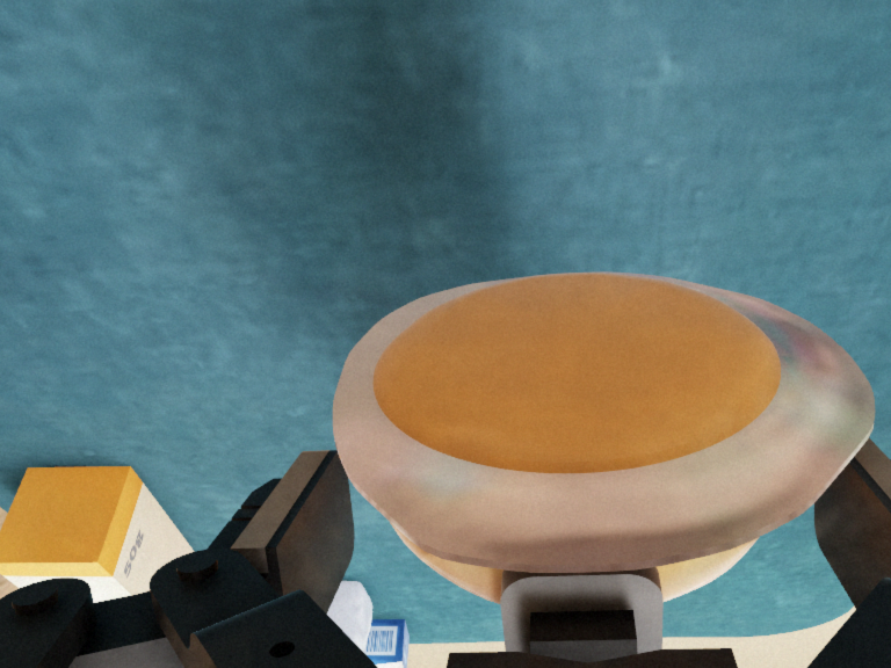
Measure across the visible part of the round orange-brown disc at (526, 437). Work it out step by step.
Actual span ~ 7.8 cm
Edge pixels: (335, 440), (871, 433)
Apparent span = sqrt((871 - 335)**2 + (440 - 433)**2) = 536 px
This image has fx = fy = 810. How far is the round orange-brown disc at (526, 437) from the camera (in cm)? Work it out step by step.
Distance from the camera = focal length * actual span / apparent span = 810 * 7.8 / 536 = 11.8 cm
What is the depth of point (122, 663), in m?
0.100
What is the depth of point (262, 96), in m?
0.312
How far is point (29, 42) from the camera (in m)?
0.292
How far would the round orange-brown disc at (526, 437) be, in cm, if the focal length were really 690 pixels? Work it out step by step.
Distance from the camera = focal length * actual span / apparent span = 690 * 7.8 / 536 = 10.0 cm
